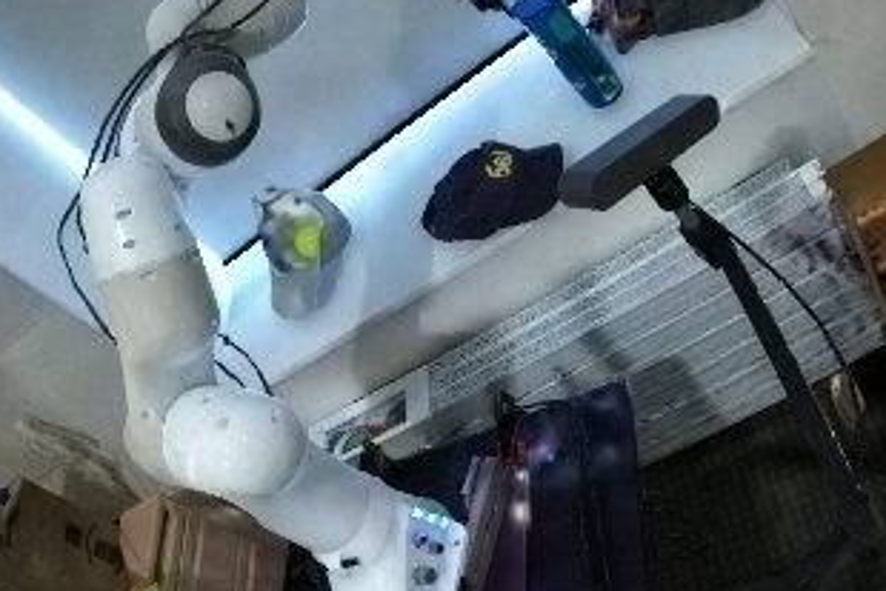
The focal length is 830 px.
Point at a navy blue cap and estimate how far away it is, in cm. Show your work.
Position in the image: (513, 187)
Edges: (491, 139), (491, 236)
Apparent size = 236 - 139 = 97 px
Actual size: about 15.6 cm
Depth = focal length * actual size / apparent size = 830 * 15.6 / 97 = 133.5 cm
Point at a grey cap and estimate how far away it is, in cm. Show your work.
Position in the image: (281, 226)
Edges: (295, 186), (317, 294)
Apparent size = sqrt((317 - 295)^2 + (294 - 186)^2) = 110 px
Actual size: about 20.6 cm
Depth = focal length * actual size / apparent size = 830 * 20.6 / 110 = 155.4 cm
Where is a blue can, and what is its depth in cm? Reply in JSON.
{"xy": [570, 38], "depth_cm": 119.5}
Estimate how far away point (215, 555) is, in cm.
167.4
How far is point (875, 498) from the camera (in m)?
1.36
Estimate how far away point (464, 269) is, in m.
1.36
